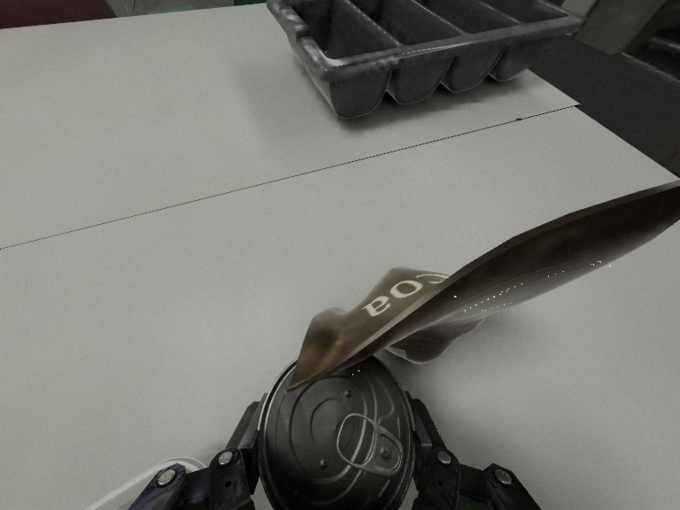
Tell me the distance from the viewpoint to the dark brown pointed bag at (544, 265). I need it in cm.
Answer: 6.9 cm
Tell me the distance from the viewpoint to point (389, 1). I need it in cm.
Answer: 47.4 cm
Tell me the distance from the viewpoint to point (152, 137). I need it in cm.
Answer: 37.8 cm
